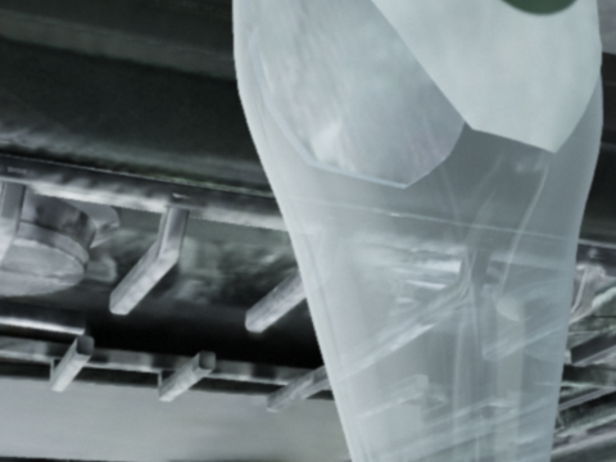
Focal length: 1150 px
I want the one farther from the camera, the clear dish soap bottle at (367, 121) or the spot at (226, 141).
That's the spot at (226, 141).
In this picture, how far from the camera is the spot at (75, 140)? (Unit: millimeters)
Estimated at 377 millimeters.
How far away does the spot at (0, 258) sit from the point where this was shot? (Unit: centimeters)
It's about 40.1 centimeters away.
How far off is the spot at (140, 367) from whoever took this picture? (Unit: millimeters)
Looks like 609 millimeters.
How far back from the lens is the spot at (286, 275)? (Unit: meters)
Close to 0.577 meters.
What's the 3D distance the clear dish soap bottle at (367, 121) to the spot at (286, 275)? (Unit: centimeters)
Around 37.9 centimeters.
